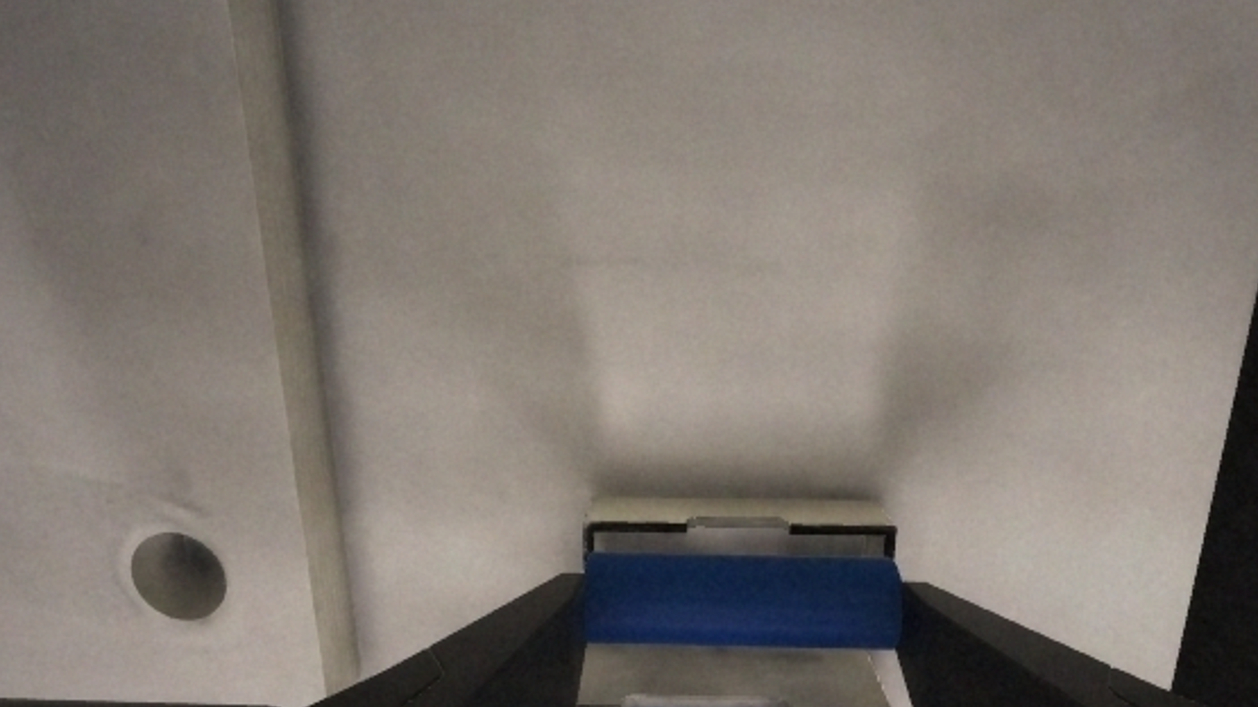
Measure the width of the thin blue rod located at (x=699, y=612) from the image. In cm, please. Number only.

1.4

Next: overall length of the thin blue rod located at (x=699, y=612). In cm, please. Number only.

4.8

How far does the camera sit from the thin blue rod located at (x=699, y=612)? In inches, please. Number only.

4.1

